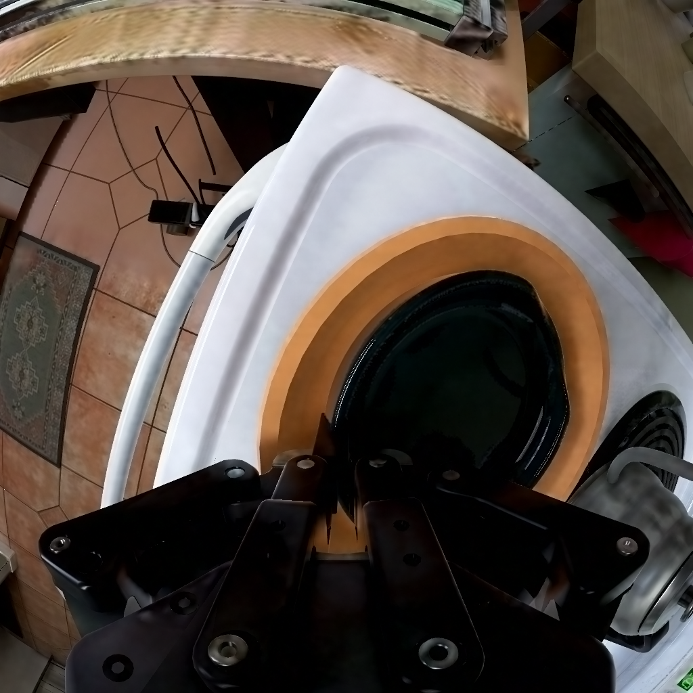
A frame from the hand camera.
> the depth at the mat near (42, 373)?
Depth: 886 millimetres.
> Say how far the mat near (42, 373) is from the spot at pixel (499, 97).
It comes to 1448 millimetres.
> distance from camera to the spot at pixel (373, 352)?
It's roughly 107 millimetres from the lens.
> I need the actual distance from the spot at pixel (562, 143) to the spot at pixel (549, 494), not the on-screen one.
Looks like 539 millimetres.
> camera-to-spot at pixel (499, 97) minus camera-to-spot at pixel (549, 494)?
The spot at pixel (499, 97) sits 35 millimetres further back.
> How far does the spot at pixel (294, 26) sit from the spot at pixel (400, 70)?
~84 millimetres
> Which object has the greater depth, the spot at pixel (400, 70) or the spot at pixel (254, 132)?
Farther: the spot at pixel (254, 132)
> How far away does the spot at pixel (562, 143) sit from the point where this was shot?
The depth is 404 millimetres.
